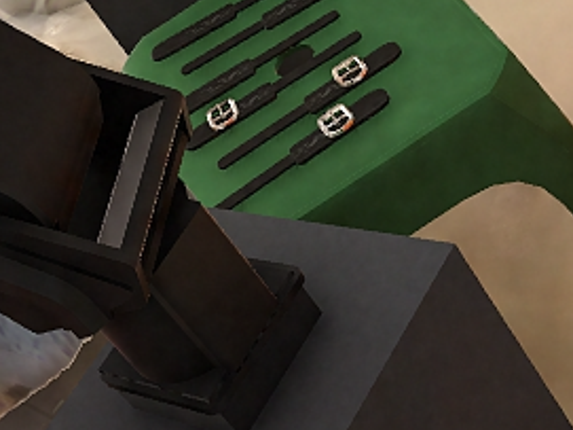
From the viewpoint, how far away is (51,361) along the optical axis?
1191 millimetres

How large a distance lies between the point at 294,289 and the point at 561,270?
552mm

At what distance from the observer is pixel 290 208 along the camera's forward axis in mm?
803

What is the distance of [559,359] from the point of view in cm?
101.1

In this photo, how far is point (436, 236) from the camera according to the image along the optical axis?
1.154 metres

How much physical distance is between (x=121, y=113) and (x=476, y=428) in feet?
0.610

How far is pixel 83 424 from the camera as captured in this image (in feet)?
1.944

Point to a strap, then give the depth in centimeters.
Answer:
(366, 109), 82.4 centimeters

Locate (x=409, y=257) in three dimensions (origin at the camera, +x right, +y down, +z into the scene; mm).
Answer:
(47, 16, 563)

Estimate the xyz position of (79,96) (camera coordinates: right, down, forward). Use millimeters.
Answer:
(-71, -41, 508)

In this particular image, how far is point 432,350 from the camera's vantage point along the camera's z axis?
21.73 inches

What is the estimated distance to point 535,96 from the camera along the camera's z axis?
0.806 metres

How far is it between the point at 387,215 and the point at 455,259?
9.91 inches

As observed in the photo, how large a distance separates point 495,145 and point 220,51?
0.220 metres

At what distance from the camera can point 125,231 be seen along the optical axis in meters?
0.483
